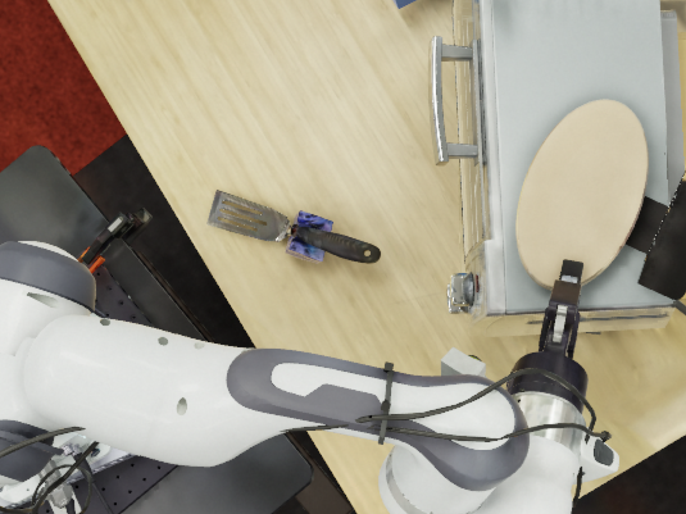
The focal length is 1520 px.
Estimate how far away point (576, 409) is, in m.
1.438
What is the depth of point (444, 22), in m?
1.836
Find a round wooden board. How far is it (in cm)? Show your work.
Position in the image: (569, 221)
Edges: (525, 176), (638, 213)
Size in the image = sqrt((638 - 525)**2 + (213 - 176)**2) = 119 px
Physical size ~ 12.1 cm
Depth = focal length * physical size / size in the image = 1520 * 12.1 / 119 = 154.6 cm
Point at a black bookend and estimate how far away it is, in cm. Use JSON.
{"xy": [664, 272], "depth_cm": 157.3}
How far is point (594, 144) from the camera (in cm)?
156.5
